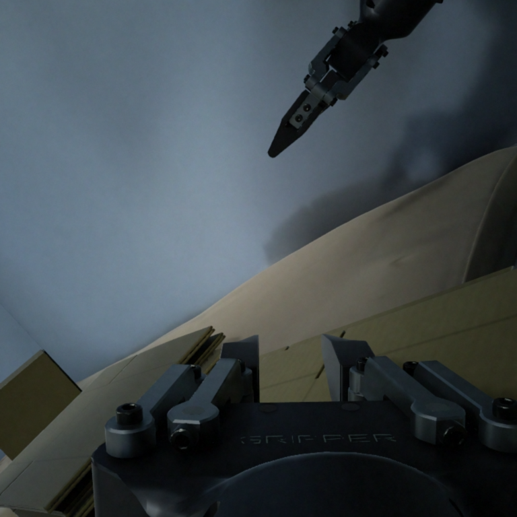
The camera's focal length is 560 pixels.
From the wrist camera view, how far is pixel (79, 491) from the fingertips in centimetres? Use a full sentence.
The gap between the jaw tips and pixel (79, 491) is about 30.3 centimeters.
Say whether pixel (372, 33) is less than 40 centimeters from the pincer tips. Reply YES or NO.
YES.
To aim at pixel (54, 486), where should the TCP go, across and up or down in centimetres? Use a full sentence.
To center pixel (54, 486) on the tool axis, the gripper moves 17.6 centimeters left and 17.6 centimeters down.
How far back from the lens is pixel (54, 486) in centimetres? Use a full sentence.
Relative to the camera, pixel (54, 486) sits at a depth of 44.8 centimeters.
